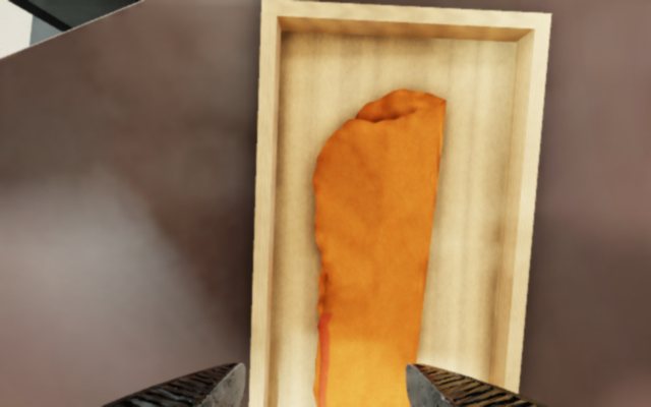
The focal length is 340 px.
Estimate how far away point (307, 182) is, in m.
0.196
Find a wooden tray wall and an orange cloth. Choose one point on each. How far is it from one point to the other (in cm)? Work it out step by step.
Wooden tray wall: pixel (269, 109), depth ≈ 17.6 cm
Orange cloth: pixel (367, 206), depth ≈ 18.3 cm
Offset in the image plane ≈ 7.3 cm
Depth offset = 18.3 - 17.6 = 0.7 cm
Distance = sqrt(offset in the image plane^2 + depth offset^2) = sqrt(7.3^2 + 0.7^2) = 7.3 cm
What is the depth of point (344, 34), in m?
0.190
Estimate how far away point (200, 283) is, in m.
0.207
